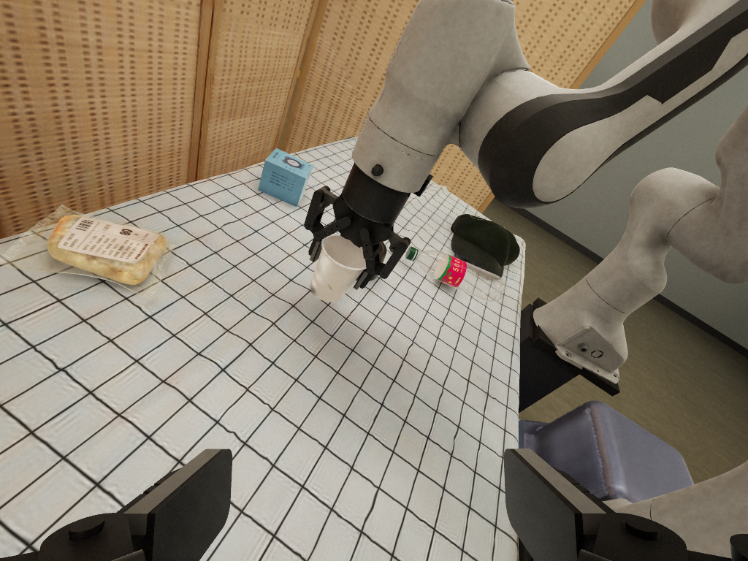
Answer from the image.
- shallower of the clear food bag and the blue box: the clear food bag
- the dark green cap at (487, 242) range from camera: 34.1 inches
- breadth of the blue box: 3.9 inches
